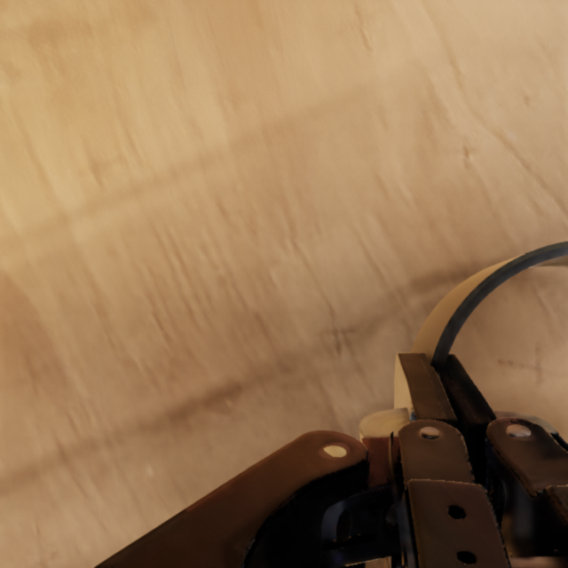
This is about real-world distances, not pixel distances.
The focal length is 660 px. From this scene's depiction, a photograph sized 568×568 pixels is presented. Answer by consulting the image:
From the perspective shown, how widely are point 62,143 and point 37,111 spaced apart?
0.015 m

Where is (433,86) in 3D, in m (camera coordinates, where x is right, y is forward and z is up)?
(0.050, 0.223, 0.067)

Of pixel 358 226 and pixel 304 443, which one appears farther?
pixel 358 226

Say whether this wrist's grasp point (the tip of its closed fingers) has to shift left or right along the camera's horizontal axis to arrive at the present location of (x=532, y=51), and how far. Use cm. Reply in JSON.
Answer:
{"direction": "right", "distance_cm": 4.8}

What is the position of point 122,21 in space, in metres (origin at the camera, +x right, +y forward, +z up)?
(-0.057, 0.233, 0.092)

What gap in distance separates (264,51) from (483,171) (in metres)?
0.085

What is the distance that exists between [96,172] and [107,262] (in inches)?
1.25

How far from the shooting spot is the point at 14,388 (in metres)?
0.225

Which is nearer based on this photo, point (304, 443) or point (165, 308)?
point (304, 443)

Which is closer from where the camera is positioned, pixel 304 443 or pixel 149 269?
pixel 304 443

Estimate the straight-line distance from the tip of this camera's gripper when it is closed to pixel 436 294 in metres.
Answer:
0.056

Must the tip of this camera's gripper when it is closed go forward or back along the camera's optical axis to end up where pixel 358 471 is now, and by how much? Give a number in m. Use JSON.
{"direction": "back", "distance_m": 0.055}

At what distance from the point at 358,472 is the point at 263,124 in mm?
144

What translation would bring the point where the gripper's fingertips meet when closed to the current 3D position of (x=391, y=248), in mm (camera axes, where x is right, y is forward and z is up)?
(1, 51, 38)

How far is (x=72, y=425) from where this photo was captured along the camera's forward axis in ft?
0.730

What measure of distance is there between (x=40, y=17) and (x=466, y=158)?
0.157 metres

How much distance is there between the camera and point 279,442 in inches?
8.54

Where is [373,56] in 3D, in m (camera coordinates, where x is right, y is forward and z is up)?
(0.030, 0.225, 0.078)

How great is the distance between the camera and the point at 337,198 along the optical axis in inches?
8.75

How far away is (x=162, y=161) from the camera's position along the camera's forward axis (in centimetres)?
22.8

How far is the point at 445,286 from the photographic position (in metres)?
0.217

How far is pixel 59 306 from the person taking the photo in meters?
0.226

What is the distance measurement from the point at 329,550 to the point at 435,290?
11.9cm

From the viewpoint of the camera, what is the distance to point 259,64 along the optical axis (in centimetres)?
22.8

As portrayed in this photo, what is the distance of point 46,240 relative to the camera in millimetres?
228
